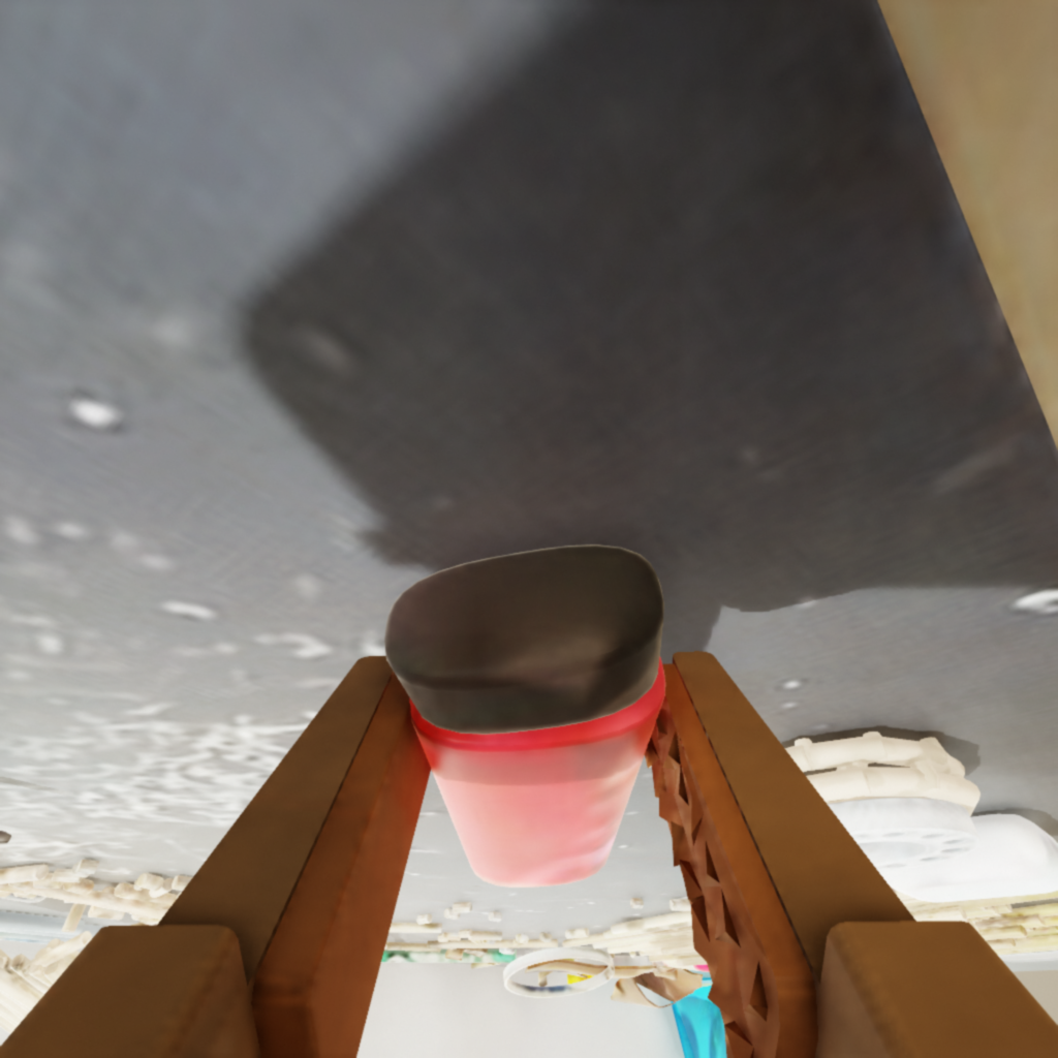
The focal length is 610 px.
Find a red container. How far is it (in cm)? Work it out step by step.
Position in the image: (543, 790)
Opposite edges: (419, 738), (664, 697)
Size in the image = √((664 − 419)² + (738 − 697)²) = 248 px
Physical size ≈ 2.3 cm
Depth = focal length × physical size ÷ size in the image = 610 × 2.3 ÷ 248 = 5.7 cm
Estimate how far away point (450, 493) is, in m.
0.070
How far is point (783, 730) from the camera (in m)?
0.126
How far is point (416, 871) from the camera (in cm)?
23.8
